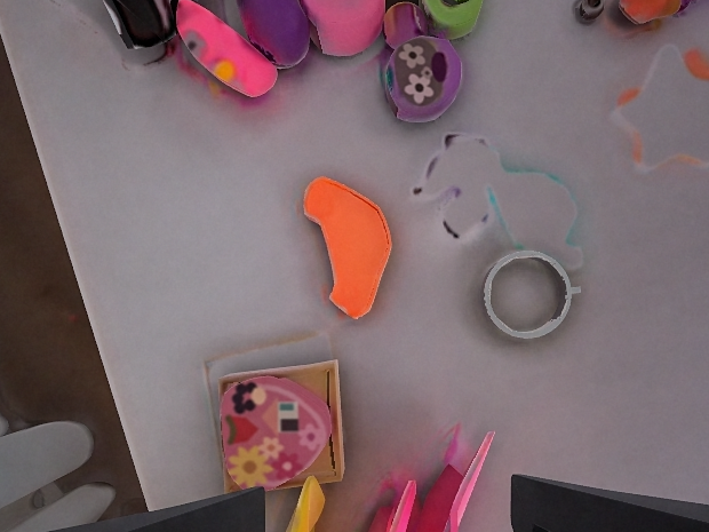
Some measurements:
Query: Let me know the depth of the pink floral toy located at 288,403. Roughly is fine. Tell me briefly.
Result: Roughly 15 centimeters from the viewpoint.
Query: How far is the surface at 124,17 to the surface at 421,118? Roughly is fine. Tell me briefly.
Result: Roughly 12 centimeters.
Query: Next: the surface at 269,40 or the surface at 525,517, which is closer to the camera? Tell me briefly.
Result: The surface at 525,517 is closer to the camera.
Query: For this image, determine the depth of the surface at 124,17. Roughly is fine. Tell me briefly.
Result: Looks like 16 centimeters.
Query: distance camera the surface at 328,445
Roughly is fine. Tell me briefly.
Result: About 16 centimeters.
